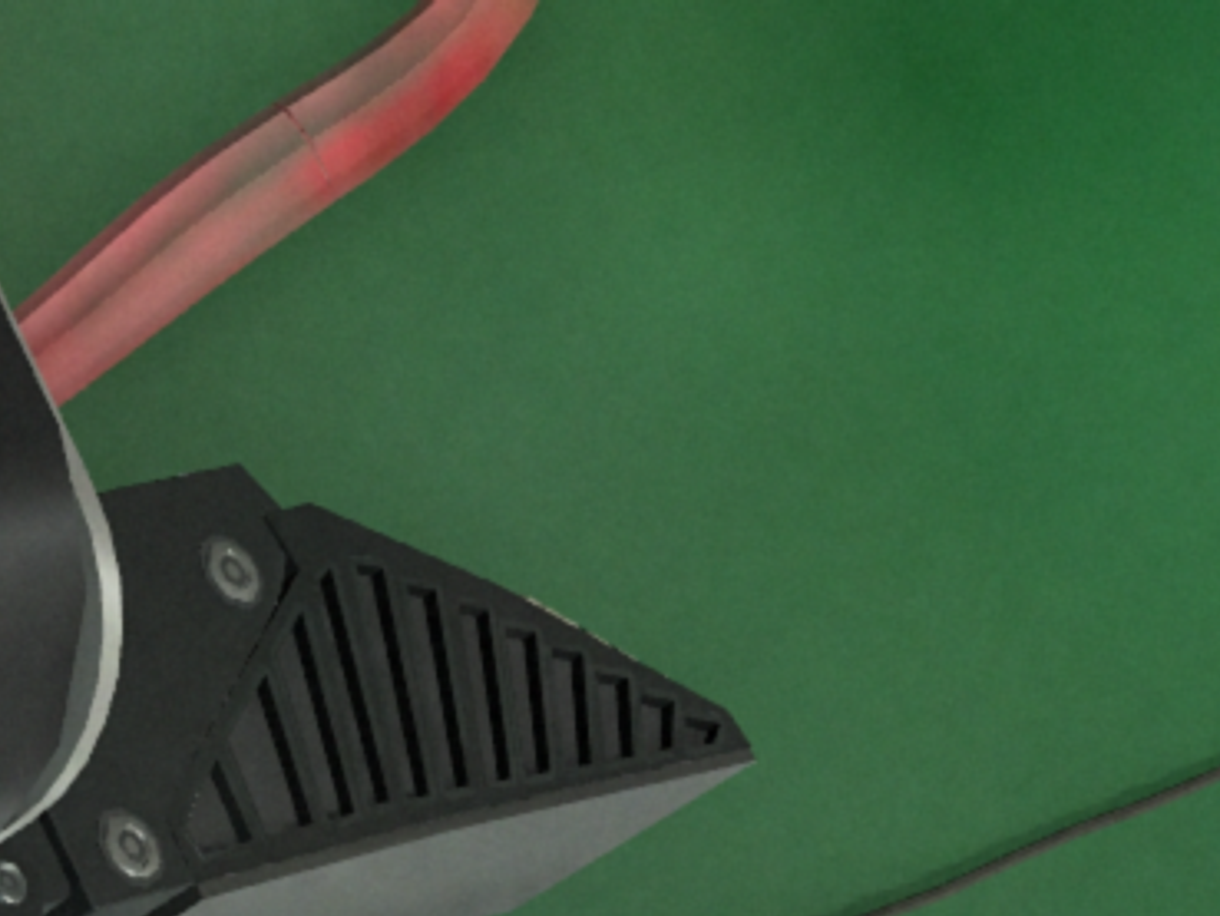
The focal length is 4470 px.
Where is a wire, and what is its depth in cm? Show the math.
Pixel: (352, 107)
Opposite edges: (238, 123), (307, 217)
Span in pixels = √((307 - 238)² + (217 - 123)²) = 117 px
Actual span ≈ 1.0 cm
Distance = focal length · actual span / span in pixels = 4470 · 1.0 / 117 = 38.2 cm
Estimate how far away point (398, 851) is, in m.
0.306
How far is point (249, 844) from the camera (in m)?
0.292
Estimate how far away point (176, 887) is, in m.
0.285
